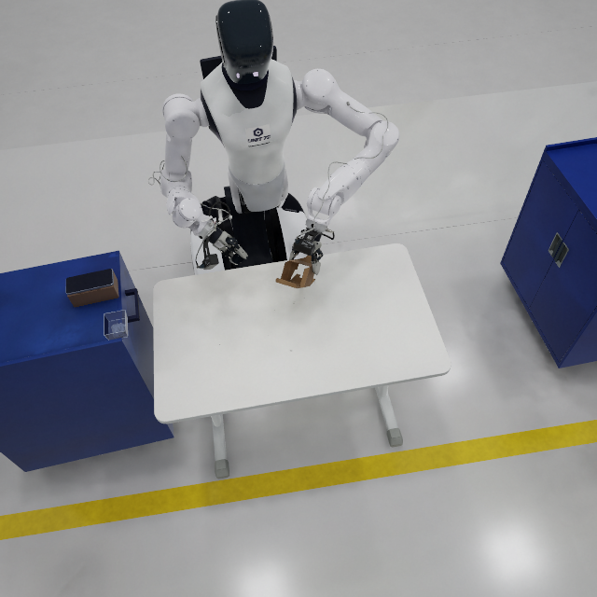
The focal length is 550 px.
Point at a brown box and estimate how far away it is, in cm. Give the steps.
Position in the image: (75, 300)
Opposite edges: (73, 306), (117, 283)
Span in the image = √((117 − 73)² + (306 − 283)²) = 50 px
Real span ≈ 16.3 cm
Distance from the camera = focal length × real span ÷ span in the image = 550 × 16.3 ÷ 50 = 179.3 cm
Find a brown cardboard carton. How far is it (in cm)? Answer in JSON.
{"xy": [301, 284], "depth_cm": 185.6}
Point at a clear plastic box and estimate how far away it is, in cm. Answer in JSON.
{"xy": [109, 319], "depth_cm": 182.1}
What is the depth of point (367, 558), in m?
2.144
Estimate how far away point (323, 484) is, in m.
2.324
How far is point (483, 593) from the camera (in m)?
2.055
